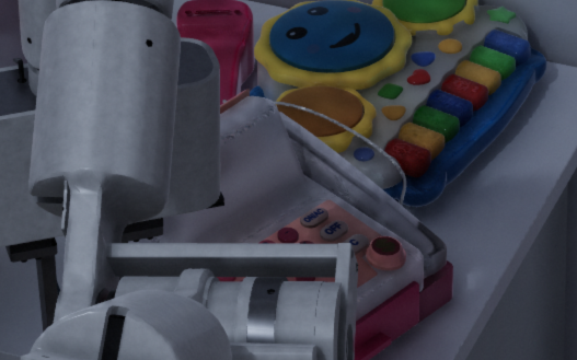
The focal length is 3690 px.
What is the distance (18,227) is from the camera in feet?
6.657

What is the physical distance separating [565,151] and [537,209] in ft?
0.233

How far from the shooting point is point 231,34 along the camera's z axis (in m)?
2.639

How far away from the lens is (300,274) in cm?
183.4

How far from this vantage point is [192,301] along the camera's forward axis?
1.699 meters

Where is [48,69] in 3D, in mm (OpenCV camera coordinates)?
(-121, -56, 1861)

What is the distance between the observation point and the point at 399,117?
254.0 cm

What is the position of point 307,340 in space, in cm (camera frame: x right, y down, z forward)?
(0.9, 7.7, 177.7)

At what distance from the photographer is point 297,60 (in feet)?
8.435

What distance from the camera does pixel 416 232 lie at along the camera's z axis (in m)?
2.434

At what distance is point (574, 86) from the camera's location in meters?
2.645

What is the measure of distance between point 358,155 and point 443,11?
0.169 m

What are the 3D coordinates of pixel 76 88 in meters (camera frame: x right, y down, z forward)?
(-0.106, -0.046, 1.844)

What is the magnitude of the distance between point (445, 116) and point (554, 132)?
9.5 centimetres

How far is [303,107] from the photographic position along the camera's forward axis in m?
2.522

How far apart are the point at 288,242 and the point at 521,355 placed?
0.337m

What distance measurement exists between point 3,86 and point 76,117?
179mm
